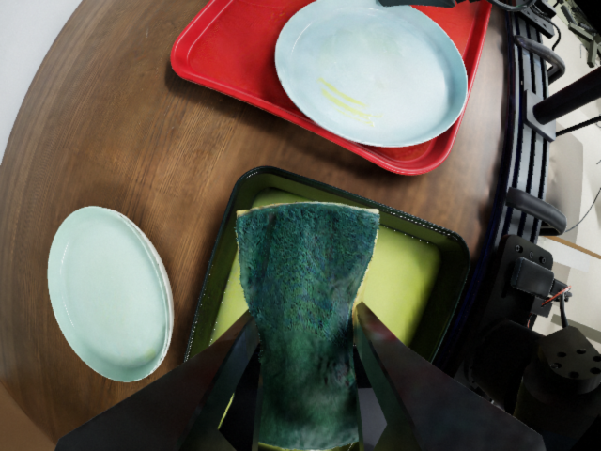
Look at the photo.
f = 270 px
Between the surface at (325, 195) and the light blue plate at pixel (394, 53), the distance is 17 centimeters.
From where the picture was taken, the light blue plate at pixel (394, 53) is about 22 centimeters away.
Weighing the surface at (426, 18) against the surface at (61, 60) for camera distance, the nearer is the surface at (426, 18).
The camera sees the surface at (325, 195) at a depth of 19 centimeters.
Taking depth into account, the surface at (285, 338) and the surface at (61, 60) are 54 centimeters apart.
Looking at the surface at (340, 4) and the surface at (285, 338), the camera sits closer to the surface at (285, 338).
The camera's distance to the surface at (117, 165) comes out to 24 centimeters.
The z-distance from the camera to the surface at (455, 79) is 21 centimeters.
